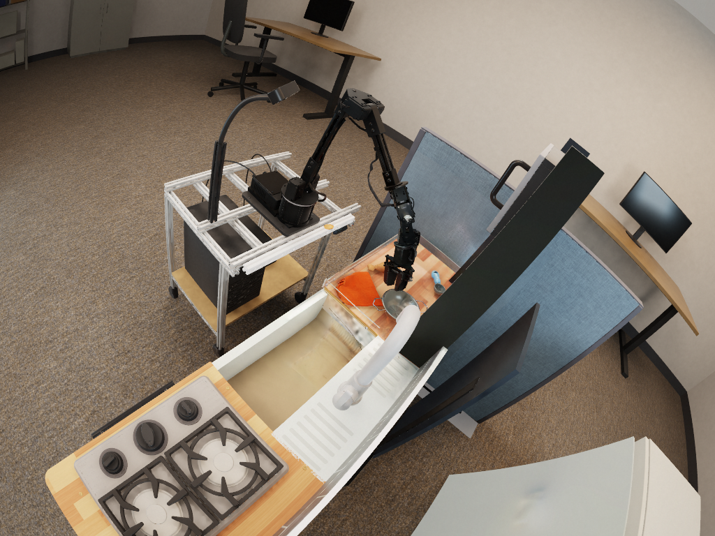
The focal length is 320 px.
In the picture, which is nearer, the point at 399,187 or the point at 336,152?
the point at 399,187

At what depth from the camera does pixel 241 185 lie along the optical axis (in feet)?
3.034

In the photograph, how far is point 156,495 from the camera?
310 mm

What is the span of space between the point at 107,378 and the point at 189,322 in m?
0.383

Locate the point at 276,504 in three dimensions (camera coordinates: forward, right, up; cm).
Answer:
(39.3, -12.4, -36.3)

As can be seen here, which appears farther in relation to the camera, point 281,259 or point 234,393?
point 281,259

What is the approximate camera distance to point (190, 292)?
38.90 inches

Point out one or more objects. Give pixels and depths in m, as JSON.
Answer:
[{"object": "knob", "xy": [144, 433], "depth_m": 0.361}, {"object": "door handle", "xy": [526, 167], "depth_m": 0.428}, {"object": "tap spout", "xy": [408, 323], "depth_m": 0.450}]

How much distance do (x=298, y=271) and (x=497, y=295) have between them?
867 millimetres

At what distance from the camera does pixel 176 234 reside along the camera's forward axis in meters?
1.344

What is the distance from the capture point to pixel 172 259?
0.984 meters

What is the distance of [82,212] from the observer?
118.5 cm

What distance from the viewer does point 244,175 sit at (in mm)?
1836

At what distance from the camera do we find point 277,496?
0.403 m

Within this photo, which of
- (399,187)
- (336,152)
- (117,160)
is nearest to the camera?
(399,187)

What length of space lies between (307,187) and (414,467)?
100.9 centimetres

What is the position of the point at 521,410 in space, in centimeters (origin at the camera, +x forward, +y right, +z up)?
(135.4, 81.4, -70.3)

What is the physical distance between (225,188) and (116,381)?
1196 millimetres
